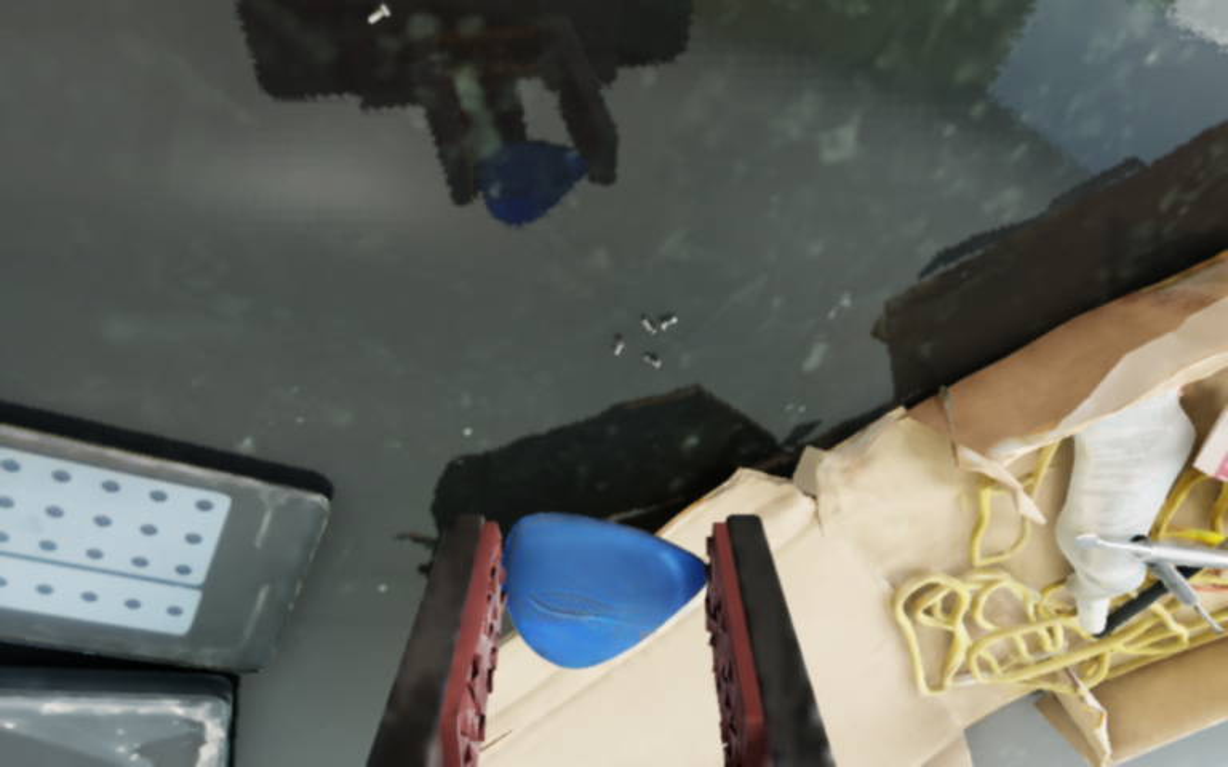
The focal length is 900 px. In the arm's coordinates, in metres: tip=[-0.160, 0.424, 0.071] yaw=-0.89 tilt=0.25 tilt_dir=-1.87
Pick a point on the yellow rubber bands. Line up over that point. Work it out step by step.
Yellow rubber bands: at (901, 590)
Spot straight below the gripper: (561, 309)
Offset right in the image: about 0.095 m
Offset up in the image: about -0.100 m
Image right, in the arm's axes = (cos(yaw), sin(yaw)) = (cos(-0.89), sin(-0.89)) = (0.629, -0.777)
Image up, in the arm's axes = (-sin(yaw), cos(yaw)) = (0.777, 0.629)
Move = offset right * image right + offset up * image up = 0.095 * (0.629, -0.777) + (-0.100) * (0.777, 0.629) = (-0.018, -0.137) m
New position = tip + move = (-0.160, 0.424) + (-0.018, -0.137) = (-0.178, 0.287) m
Distance to move = sqrt((-0.018)^2 + (-0.137)^2) = 0.138 m
Already lined up (within 0.02 m)? 0.138 >= 0.02, so no
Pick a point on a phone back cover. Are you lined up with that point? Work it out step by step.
Phone back cover: at (117, 580)
Spot straight below the gripper: (561, 309)
Offset right in the image: about -0.115 m
Offset up in the image: about -0.070 m
Image right, in the arm's axes = (cos(yaw), sin(yaw)) = (cos(-0.89), sin(-0.89)) = (0.629, -0.777)
Image up, in the arm's axes = (-sin(yaw), cos(yaw)) = (0.777, 0.629)
Move = offset right * image right + offset up * image up = -0.115 * (0.629, -0.777) + (-0.070) * (0.777, 0.629) = (-0.127, 0.045) m
New position = tip + move = (-0.160, 0.424) + (-0.127, 0.045) = (-0.287, 0.469) m
Distance to move = sqrt((-0.127)^2 + 0.045^2) = 0.135 m
Lined up (within 0.02 m)? 0.135 >= 0.02, so no
